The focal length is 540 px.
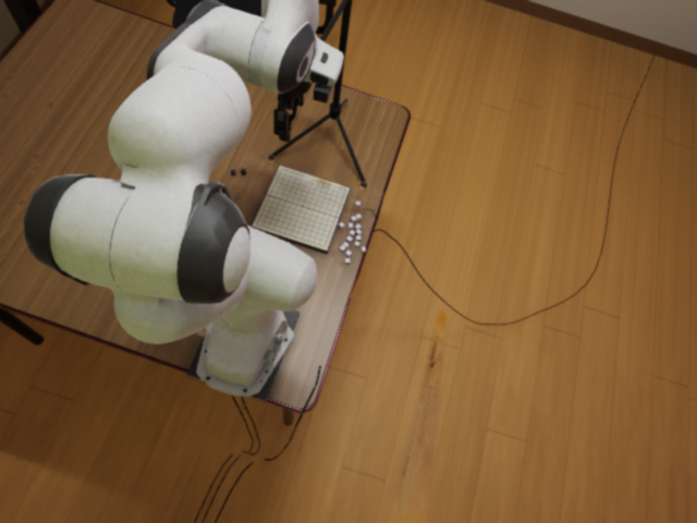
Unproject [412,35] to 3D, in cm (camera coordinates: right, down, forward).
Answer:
(31.6, -111.8, 267.2)

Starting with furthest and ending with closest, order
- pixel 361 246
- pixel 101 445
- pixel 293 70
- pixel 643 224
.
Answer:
pixel 643 224, pixel 101 445, pixel 361 246, pixel 293 70

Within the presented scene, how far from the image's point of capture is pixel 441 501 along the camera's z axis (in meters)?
1.782

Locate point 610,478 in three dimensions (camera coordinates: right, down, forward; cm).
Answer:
(91.7, 76.1, 186.6)

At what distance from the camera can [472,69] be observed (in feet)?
8.595

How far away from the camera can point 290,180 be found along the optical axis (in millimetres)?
1345

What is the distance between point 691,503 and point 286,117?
193.0 centimetres

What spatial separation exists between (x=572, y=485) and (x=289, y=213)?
4.540 feet

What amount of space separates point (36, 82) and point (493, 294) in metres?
1.649

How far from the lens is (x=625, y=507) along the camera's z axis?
183.1cm

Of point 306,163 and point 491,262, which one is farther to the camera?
point 491,262

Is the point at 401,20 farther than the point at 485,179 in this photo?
Yes

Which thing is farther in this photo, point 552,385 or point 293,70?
point 552,385

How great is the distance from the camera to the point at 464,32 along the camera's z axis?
272.2 cm

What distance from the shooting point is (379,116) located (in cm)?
148.0

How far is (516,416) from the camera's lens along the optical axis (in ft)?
6.317

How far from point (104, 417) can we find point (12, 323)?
407mm

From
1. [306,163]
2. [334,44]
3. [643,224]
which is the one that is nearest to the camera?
[306,163]

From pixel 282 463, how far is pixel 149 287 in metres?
1.416

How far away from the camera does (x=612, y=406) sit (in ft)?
6.482

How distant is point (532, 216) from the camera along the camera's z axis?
2295mm

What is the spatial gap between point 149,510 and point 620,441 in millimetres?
1613

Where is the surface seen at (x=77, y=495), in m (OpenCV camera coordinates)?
(-0.827, 0.715, 1.691)
